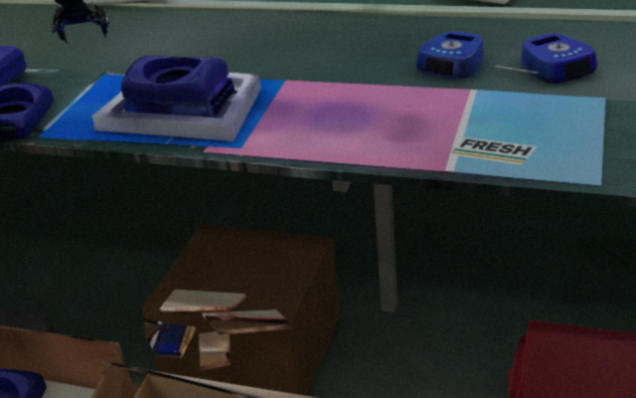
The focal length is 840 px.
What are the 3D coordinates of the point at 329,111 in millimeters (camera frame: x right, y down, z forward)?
(27, -203, 1950)

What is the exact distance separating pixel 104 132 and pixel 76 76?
37.9 centimetres

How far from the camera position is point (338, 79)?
214.8cm

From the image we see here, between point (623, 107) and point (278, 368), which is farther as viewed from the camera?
point (278, 368)

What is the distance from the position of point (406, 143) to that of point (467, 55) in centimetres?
40.5

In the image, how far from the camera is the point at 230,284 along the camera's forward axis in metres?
2.170

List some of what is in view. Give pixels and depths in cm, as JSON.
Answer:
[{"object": "blue speaker", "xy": [459, 56], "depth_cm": 206.8}, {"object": "light blue printed sheet", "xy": [531, 127], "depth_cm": 180.4}, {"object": "pink card sheet", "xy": [371, 129], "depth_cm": 186.0}]

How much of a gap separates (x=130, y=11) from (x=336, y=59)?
32.82 inches

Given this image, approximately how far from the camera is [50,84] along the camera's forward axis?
2.229 metres

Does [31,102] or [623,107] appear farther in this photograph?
[31,102]

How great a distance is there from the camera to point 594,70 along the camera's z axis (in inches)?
80.29

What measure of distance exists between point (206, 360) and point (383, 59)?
91.1cm

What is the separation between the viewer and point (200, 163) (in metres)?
1.828

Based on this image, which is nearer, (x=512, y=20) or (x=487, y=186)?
(x=487, y=186)

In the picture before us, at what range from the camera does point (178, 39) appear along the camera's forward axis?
8.114 ft

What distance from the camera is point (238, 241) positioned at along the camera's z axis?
2.326m

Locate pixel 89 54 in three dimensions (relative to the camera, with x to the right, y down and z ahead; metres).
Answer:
(-0.665, -0.422, 2.437)

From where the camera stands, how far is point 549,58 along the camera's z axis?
201.4 centimetres
